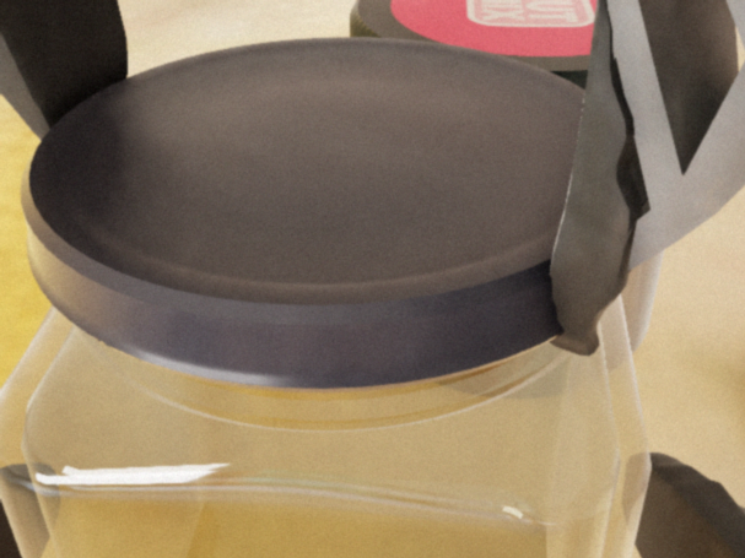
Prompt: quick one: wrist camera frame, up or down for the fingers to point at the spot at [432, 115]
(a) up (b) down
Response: a

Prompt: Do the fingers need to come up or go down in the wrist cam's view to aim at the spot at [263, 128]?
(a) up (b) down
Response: a

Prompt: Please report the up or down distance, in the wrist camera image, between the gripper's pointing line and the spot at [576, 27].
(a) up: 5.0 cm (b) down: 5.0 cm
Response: a

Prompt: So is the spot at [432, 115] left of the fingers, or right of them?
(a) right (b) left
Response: a

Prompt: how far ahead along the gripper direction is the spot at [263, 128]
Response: 0.8 cm.

